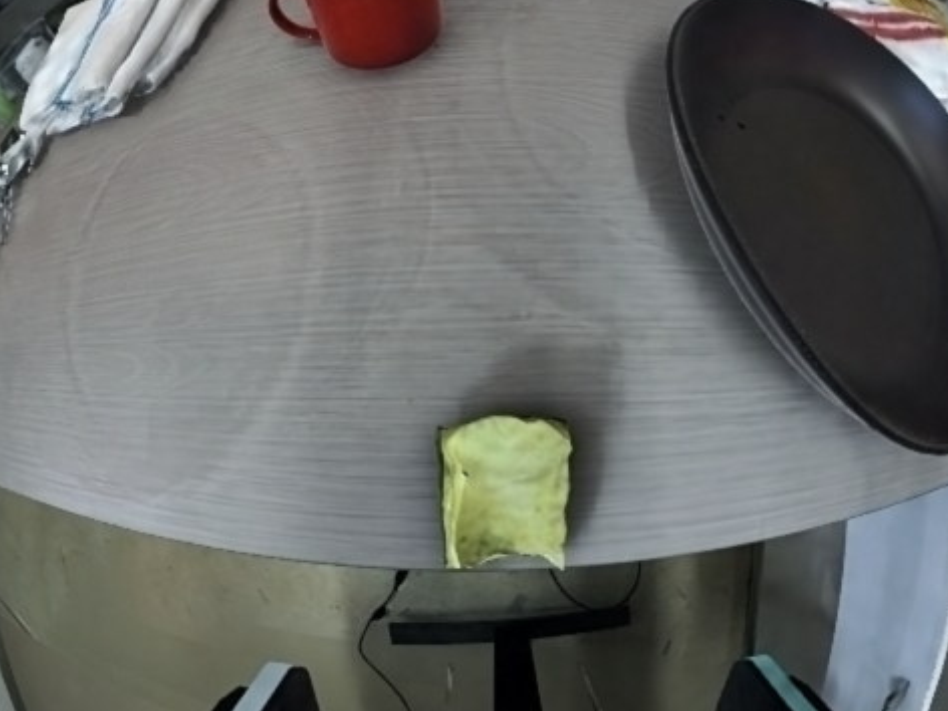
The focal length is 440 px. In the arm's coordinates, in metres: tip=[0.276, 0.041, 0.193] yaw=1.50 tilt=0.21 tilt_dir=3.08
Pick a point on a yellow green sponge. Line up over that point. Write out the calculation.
Yellow green sponge: pixel (489, 489)
Going straight down, the gripper lands at: (508, 555)
Error right in the picture ≈ -0.008 m
Error up in the picture ≈ 0.030 m
Picture right, in the arm's axes = (cos(yaw), sin(yaw)) = (cos(1.50), sin(1.50)) = (0.071, 0.997)
Picture up, in the arm's axes = (-sin(yaw), cos(yaw)) = (-0.997, 0.071)
Move = error right * picture right + error up * picture up = -0.008 * (0.071, 0.997) + 0.030 * (-0.997, 0.071) = (-0.030, -0.006) m
Goal = tip + move = (0.276, 0.041) + (-0.030, -0.006) = (0.246, 0.035) m
Length of the move = sqrt((-0.030)^2 + (-0.006)^2) = 0.031 m
Lined up before the move (within 0.02 m)? 0.031 >= 0.02, so no
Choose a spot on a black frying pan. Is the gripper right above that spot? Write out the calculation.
Black frying pan: pixel (826, 173)
Going straight down, the gripper lands at: (508, 555)
Error right in the picture ≈ 0.212 m
Error up in the picture ≈ 0.210 m
Picture right, in the arm's axes = (cos(yaw), sin(yaw)) = (cos(1.50), sin(1.50)) = (0.071, 0.997)
Picture up, in the arm's axes = (-sin(yaw), cos(yaw)) = (-0.997, 0.071)
Move = error right * picture right + error up * picture up = 0.212 * (0.071, 0.997) + 0.210 * (-0.997, 0.071) = (-0.194, 0.226) m
Goal = tip + move = (0.276, 0.041) + (-0.194, 0.226) = (0.082, 0.267) m
Length of the move = sqrt((-0.194)^2 + 0.226^2) = 0.298 m
Lined up (within 0.02 m)? 0.298 >= 0.02, so no
